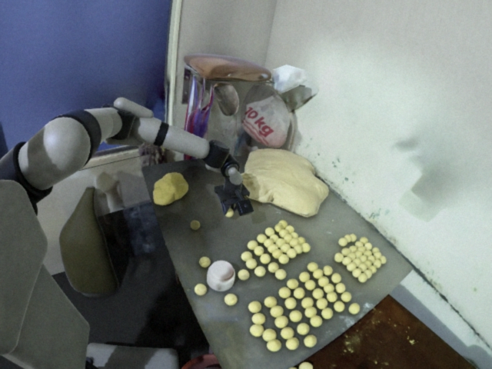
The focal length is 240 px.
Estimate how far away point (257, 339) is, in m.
0.53
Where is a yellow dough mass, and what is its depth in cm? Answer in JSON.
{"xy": [177, 186], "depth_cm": 91.1}
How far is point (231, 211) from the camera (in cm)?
82.2
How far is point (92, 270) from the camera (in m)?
1.12
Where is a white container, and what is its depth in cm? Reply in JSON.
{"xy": [219, 274], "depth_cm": 61.4}
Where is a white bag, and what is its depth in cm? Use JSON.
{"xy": [268, 111], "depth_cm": 118.4}
